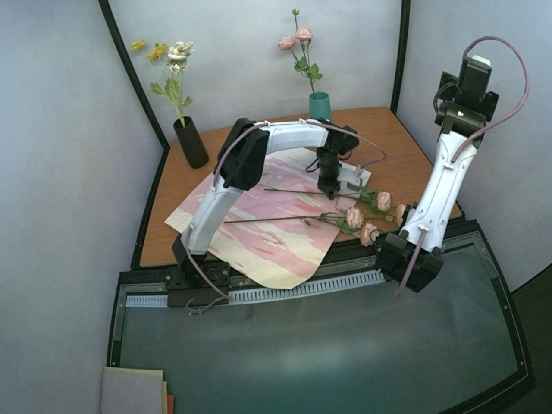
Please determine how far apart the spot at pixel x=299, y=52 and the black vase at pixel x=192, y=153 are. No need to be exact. about 62 cm
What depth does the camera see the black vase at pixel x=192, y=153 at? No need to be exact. about 94 cm
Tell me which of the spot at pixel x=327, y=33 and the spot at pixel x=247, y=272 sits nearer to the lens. the spot at pixel x=247, y=272
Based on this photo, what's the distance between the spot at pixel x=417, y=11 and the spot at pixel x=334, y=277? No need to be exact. about 107 cm
